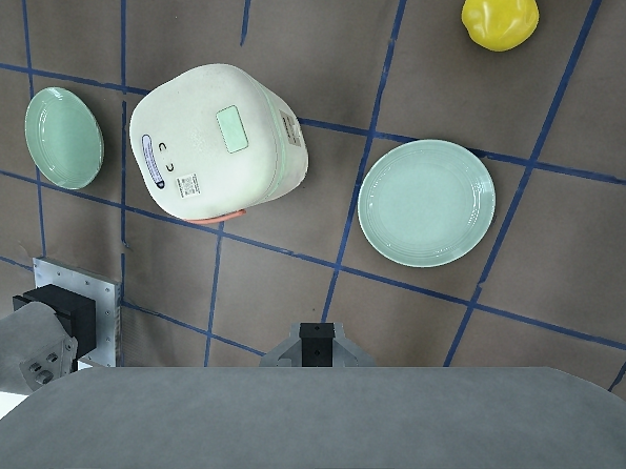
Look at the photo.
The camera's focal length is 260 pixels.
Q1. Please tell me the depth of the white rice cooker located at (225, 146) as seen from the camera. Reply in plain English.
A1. Approximately 28.9 centimetres.

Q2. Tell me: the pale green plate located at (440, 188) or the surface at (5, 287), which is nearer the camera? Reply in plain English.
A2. The pale green plate located at (440, 188) is closest.

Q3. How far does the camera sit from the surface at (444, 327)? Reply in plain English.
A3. Its depth is about 47.1 centimetres.

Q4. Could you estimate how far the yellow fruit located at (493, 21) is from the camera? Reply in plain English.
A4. 31.7 centimetres or so.

